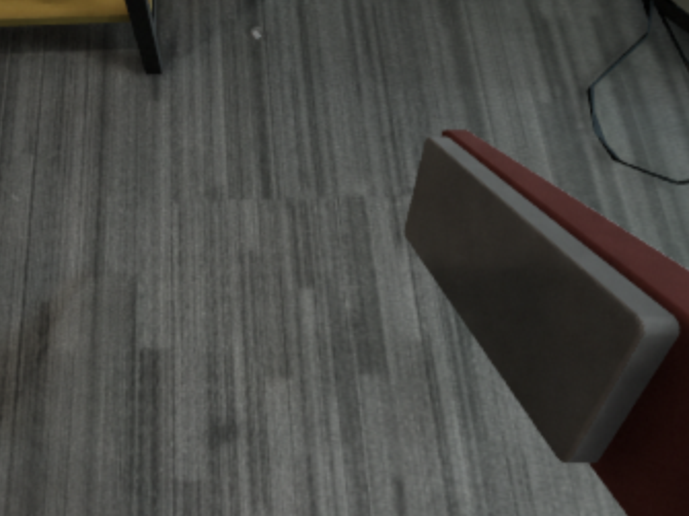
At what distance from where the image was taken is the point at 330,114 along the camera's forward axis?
66.8cm

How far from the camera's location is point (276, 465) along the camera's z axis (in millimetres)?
579

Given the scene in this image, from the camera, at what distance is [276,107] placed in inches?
25.46

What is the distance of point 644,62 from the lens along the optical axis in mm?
819

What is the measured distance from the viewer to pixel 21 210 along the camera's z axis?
0.521 m

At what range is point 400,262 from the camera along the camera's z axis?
2.170 feet

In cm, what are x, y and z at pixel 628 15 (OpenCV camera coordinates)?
(39.5, -38.6, 82.9)

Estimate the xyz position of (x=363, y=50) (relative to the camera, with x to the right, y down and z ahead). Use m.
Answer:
(0.009, -0.318, 0.699)

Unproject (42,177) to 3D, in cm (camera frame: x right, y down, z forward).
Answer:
(-41.6, -11.0, 53.5)

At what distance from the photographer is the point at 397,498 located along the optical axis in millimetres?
615

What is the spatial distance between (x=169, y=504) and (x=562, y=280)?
601mm

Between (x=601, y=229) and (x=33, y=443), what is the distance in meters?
0.630

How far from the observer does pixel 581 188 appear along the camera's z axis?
2.466 feet

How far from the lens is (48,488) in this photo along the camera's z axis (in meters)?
0.497
